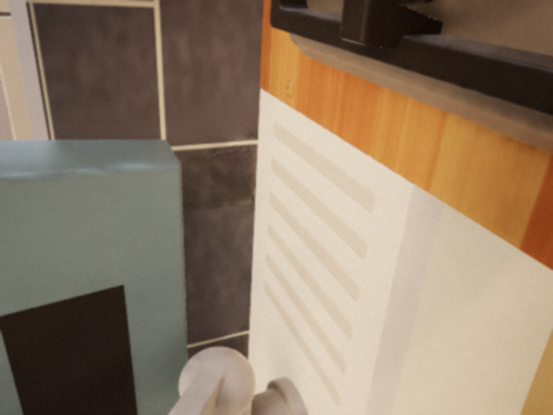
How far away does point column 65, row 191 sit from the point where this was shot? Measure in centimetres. 17.4 cm
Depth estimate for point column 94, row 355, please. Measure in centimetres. 21.1 cm
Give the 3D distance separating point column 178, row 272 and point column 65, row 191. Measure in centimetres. 6.5 cm
